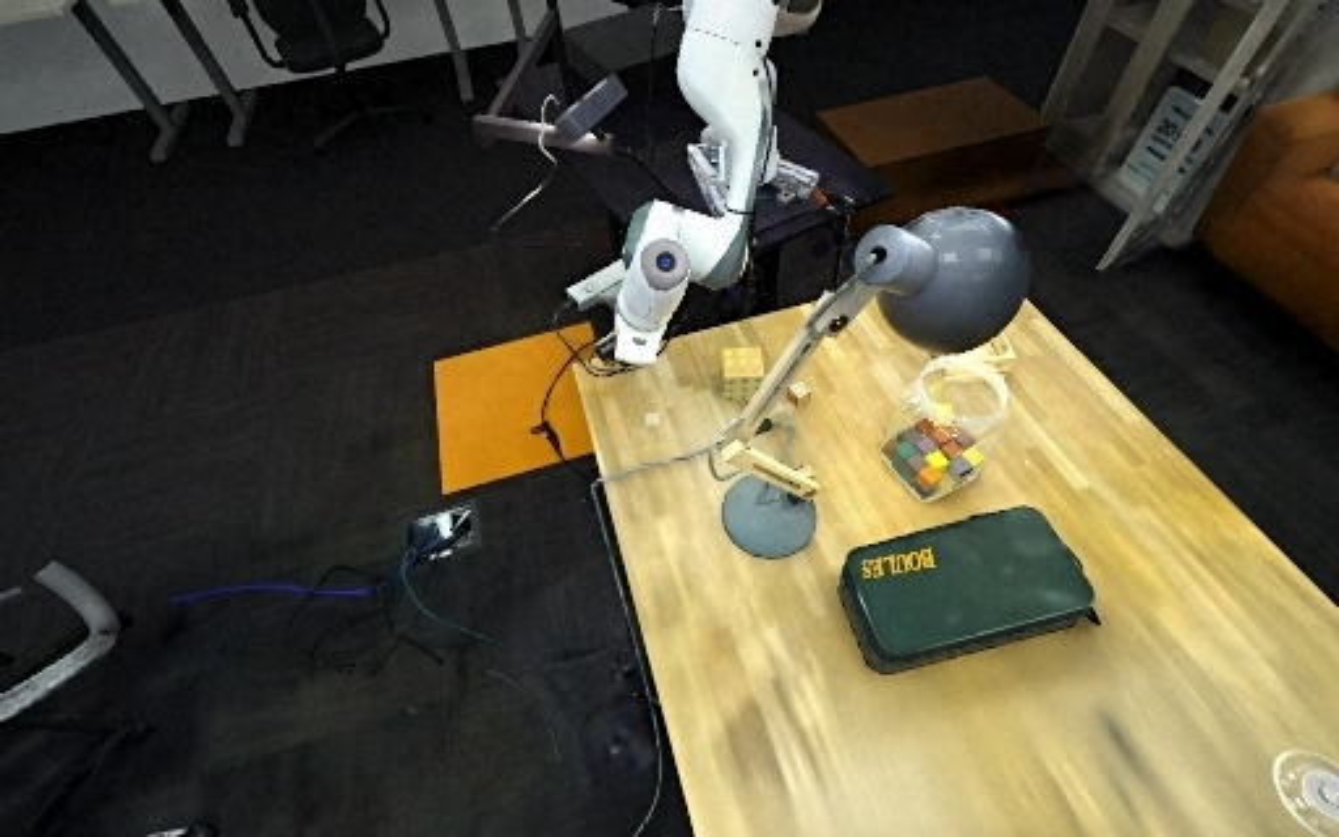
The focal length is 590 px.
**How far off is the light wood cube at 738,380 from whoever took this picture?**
40.2 inches.

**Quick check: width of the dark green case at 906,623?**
6.5 inches.

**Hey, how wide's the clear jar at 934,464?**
6.2 inches.

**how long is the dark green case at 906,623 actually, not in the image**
12.1 inches.

